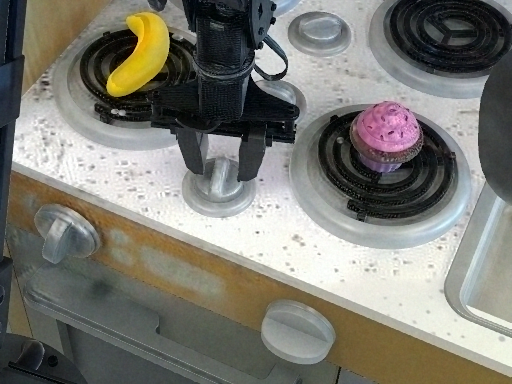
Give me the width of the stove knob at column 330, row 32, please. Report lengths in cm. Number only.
3.6
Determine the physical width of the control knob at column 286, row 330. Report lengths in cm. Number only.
5.2
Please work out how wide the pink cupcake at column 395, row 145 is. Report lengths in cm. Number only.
4.6
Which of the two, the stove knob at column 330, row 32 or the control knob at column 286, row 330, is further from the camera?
stove knob
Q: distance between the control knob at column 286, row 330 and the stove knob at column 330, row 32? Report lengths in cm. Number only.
26.1
